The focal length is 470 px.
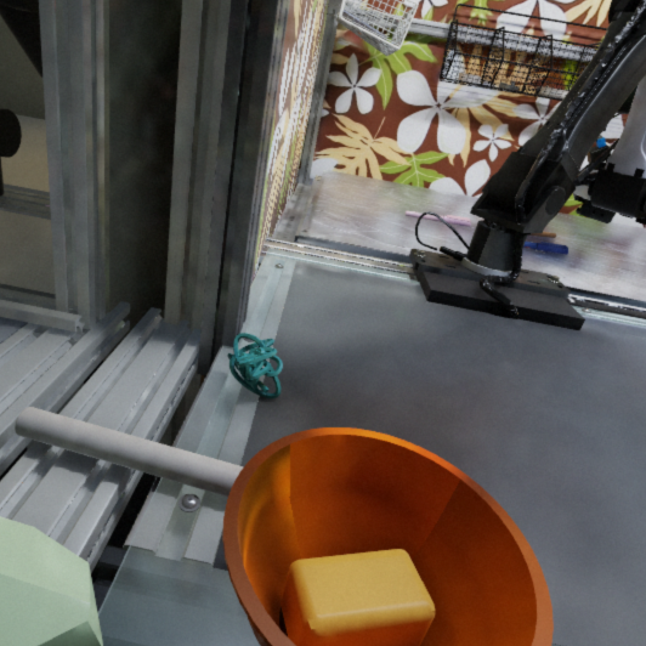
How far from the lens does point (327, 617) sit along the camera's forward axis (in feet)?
0.585

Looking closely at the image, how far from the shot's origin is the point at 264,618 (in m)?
0.143

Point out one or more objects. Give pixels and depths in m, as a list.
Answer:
- light grey cylinder (198, 471): 0.248 m
- sponge (336, 622): 0.178 m
- white wire basket (389, 45): 0.986 m

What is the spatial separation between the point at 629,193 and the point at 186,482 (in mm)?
752

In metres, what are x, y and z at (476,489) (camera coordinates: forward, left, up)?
(0.214, -0.065, -0.072)

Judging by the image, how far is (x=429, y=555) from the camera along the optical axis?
22.3 cm

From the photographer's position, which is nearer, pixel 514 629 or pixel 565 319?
pixel 514 629

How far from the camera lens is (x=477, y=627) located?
19.2 centimetres

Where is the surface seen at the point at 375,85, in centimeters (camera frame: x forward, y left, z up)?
(127.0, -13.5, 63.3)

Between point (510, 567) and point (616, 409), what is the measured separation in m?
0.304

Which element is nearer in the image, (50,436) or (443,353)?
(50,436)

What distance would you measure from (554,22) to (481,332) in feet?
3.521

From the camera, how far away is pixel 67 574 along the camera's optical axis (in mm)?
162

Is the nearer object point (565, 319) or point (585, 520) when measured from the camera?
point (585, 520)

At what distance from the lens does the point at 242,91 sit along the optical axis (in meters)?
0.315

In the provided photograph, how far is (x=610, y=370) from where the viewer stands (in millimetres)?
506

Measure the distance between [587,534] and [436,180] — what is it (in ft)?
3.987

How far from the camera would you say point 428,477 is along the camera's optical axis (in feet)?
0.744
